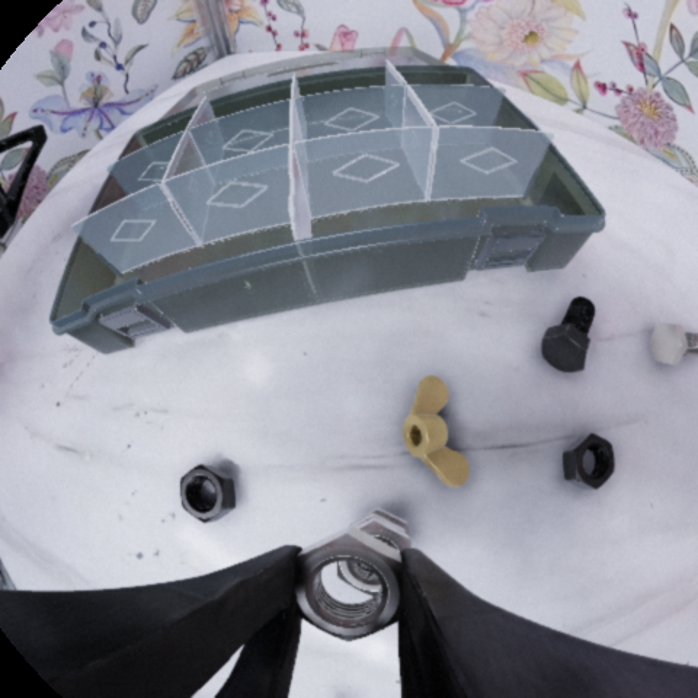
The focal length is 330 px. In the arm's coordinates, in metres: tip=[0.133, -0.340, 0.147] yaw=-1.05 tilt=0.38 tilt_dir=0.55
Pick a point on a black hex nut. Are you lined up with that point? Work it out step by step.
Black hex nut: pixel (575, 467)
Where the gripper would land: (366, 532)
Error right in the picture ~ 0.092 m
Error up in the picture ~ 0.022 m
Picture right, in the arm's axes = (cos(yaw), sin(yaw)) = (cos(-1.05), sin(-1.05)) = (0.498, -0.867)
Picture up, in the arm's axes = (-sin(yaw), cos(yaw)) = (0.867, 0.498)
Move = error right * picture right + error up * picture up = 0.092 * (0.498, -0.867) + 0.022 * (0.867, 0.498) = (0.065, -0.069) m
Goal = tip + move = (0.133, -0.340) + (0.065, -0.069) = (0.198, -0.409) m
Length of the move = sqrt(0.065**2 + (-0.069)**2) = 0.095 m
Lined up (within 0.02 m)? 0.095 >= 0.02, so no
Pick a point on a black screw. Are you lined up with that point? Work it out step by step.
Black screw: pixel (579, 316)
Where the gripper would land: (366, 532)
Error right in the picture ~ 0.106 m
Error up in the picture ~ 0.094 m
Picture right, in the arm's axes = (cos(yaw), sin(yaw)) = (cos(-1.05), sin(-1.05)) = (0.498, -0.867)
Picture up, in the arm's axes = (-sin(yaw), cos(yaw)) = (0.867, 0.498)
Move = error right * picture right + error up * picture up = 0.106 * (0.498, -0.867) + 0.094 * (0.867, 0.498) = (0.134, -0.045) m
Goal = tip + move = (0.133, -0.340) + (0.134, -0.045) = (0.267, -0.385) m
Length of the move = sqrt(0.134**2 + (-0.045)**2) = 0.141 m
Lined up (within 0.02 m)? 0.141 >= 0.02, so no
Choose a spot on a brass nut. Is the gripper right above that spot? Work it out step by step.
Brass nut: pixel (422, 432)
Where the gripper would land: (366, 532)
Error right in the picture ~ 0.023 m
Error up in the picture ~ 0.041 m
Picture right, in the arm's axes = (cos(yaw), sin(yaw)) = (cos(-1.05), sin(-1.05)) = (0.498, -0.867)
Picture up, in the arm's axes = (-sin(yaw), cos(yaw)) = (0.867, 0.498)
Move = error right * picture right + error up * picture up = 0.023 * (0.498, -0.867) + 0.041 * (0.867, 0.498) = (0.047, 0.000) m
Goal = tip + move = (0.133, -0.340) + (0.047, 0.000) = (0.180, -0.340) m
Length of the move = sqrt(0.047**2 + 0.000**2) = 0.047 m
Lined up (within 0.02 m)? 0.047 >= 0.02, so no
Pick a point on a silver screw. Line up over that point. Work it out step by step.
Silver screw: pixel (662, 341)
Where the gripper would land: (366, 532)
Error right in the picture ~ 0.172 m
Error up in the picture ~ 0.083 m
Picture right, in the arm's axes = (cos(yaw), sin(yaw)) = (cos(-1.05), sin(-1.05)) = (0.498, -0.867)
Picture up, in the arm's axes = (-sin(yaw), cos(yaw)) = (0.867, 0.498)
Move = error right * picture right + error up * picture up = 0.172 * (0.498, -0.867) + 0.083 * (0.867, 0.498) = (0.158, -0.108) m
Goal = tip + move = (0.133, -0.340) + (0.158, -0.108) = (0.291, -0.448) m
Length of the move = sqrt(0.158**2 + (-0.108)**2) = 0.191 m
Lined up before moving (within 0.02 m)? 0.191 >= 0.02, so no
